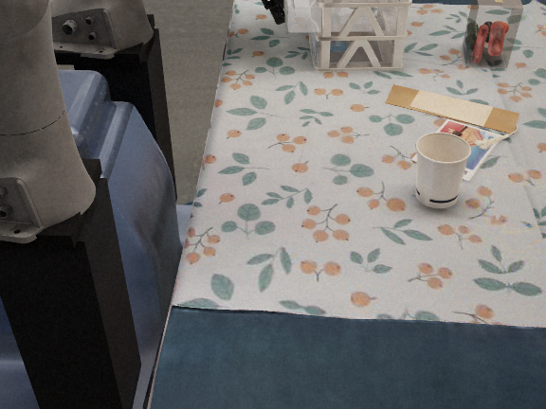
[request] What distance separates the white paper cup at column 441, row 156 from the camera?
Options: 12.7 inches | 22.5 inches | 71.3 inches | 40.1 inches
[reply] 40.1 inches
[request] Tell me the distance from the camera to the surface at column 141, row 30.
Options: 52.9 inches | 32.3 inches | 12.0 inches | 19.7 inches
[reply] 52.9 inches
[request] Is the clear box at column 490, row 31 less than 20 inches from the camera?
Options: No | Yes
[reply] No
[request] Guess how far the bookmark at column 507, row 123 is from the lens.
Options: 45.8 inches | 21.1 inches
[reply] 45.8 inches
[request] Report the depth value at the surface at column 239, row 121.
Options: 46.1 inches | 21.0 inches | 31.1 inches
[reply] 46.1 inches
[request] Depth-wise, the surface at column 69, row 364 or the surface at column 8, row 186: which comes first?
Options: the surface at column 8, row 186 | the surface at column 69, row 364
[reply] the surface at column 8, row 186
